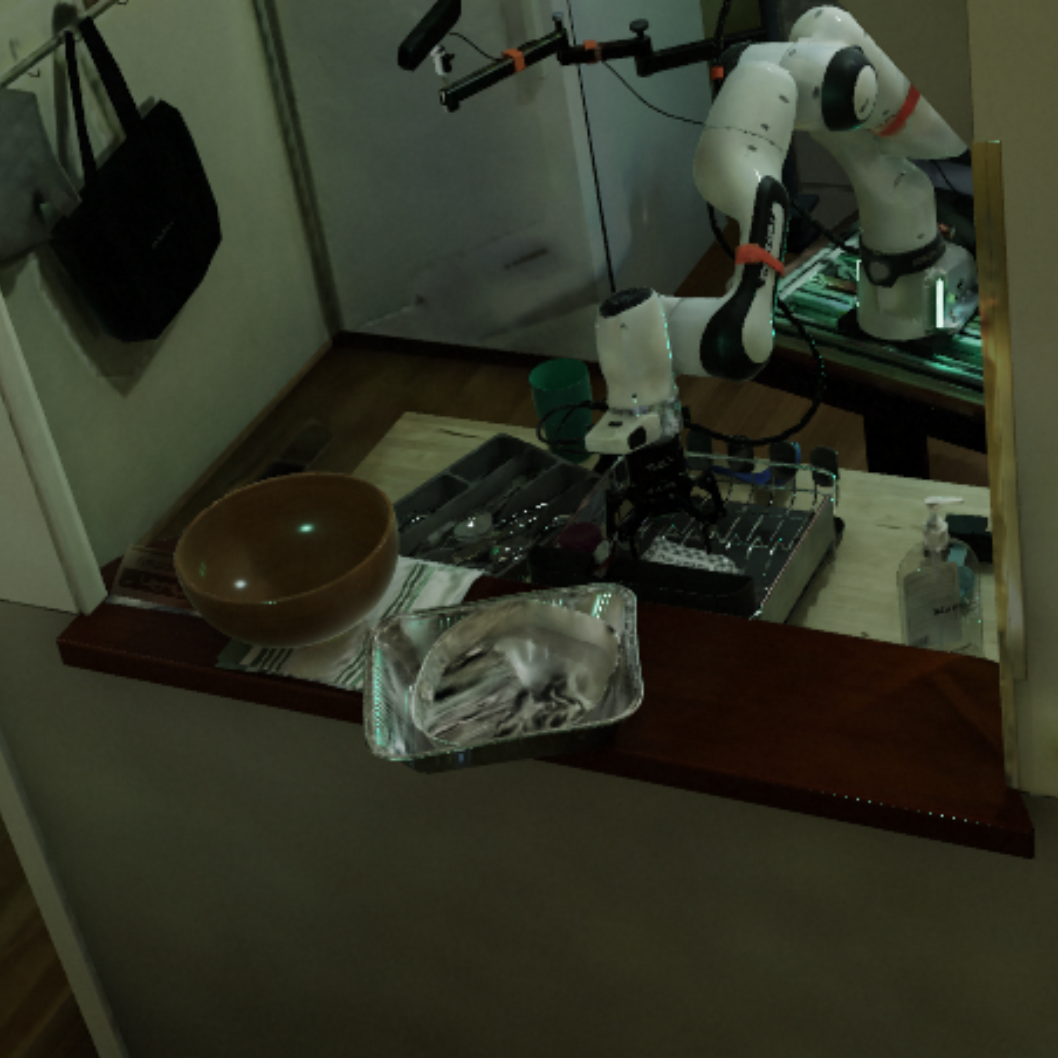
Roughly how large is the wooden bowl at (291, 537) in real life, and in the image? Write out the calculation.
Actual size ≈ 26.6 cm
Edge pixels: (187, 596), (397, 526)
Apparent size = √((397 − 187)² + (596 − 526)²) = 221 px
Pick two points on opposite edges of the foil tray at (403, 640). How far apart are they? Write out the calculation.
Actual size ≈ 32.0 cm
Edge pixels: (363, 700), (638, 659)
Apparent size = √((638 − 363)² + (700 − 659)²) = 278 px
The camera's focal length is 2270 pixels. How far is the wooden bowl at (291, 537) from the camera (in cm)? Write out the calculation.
Depth = focal length × actual size ÷ apparent size = 2270 × 26.6 ÷ 221 = 273.2 cm
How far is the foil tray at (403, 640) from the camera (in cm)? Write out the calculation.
Depth = focal length × actual size ÷ apparent size = 2270 × 32.0 ÷ 278 = 261.3 cm
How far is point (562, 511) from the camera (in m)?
3.193
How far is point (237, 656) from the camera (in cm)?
280.9
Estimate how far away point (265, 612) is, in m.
2.677
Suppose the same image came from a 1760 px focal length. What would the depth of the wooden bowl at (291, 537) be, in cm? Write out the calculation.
Depth = focal length × actual size ÷ apparent size = 1760 × 26.6 ÷ 221 = 211.8 cm
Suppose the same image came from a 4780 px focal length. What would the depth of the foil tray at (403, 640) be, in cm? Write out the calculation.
Depth = focal length × actual size ÷ apparent size = 4780 × 32.0 ÷ 278 = 550.2 cm
